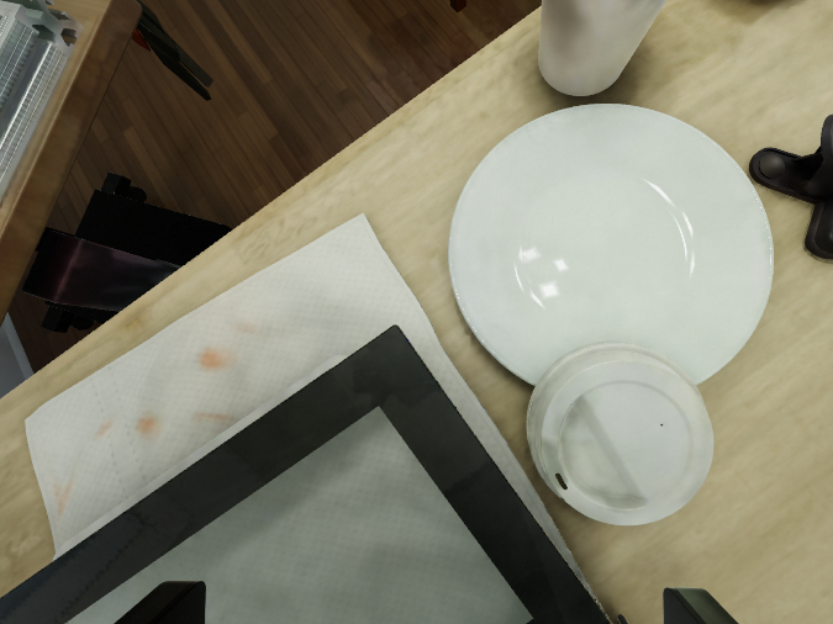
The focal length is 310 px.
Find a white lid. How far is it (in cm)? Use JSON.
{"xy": [615, 456], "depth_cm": 14.9}
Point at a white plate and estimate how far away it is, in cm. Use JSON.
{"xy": [662, 212], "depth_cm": 18.7}
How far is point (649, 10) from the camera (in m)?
0.153
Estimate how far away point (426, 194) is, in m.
0.207
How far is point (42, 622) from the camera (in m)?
0.136
